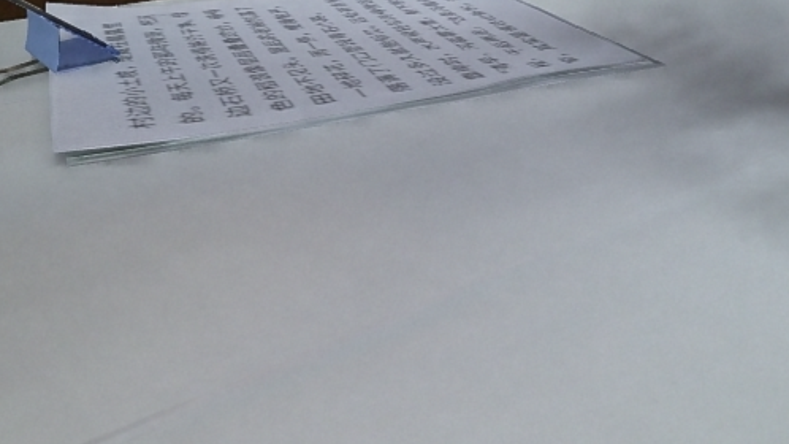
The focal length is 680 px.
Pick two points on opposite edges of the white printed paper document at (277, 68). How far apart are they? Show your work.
Actual size ≈ 30.4 cm
Endpoints: (49, 85), (619, 44)
Apparent size = √((619 - 49)² + (85 - 44)²) = 571 px
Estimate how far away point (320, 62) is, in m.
0.364
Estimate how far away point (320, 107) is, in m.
0.314
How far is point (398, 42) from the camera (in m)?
0.394
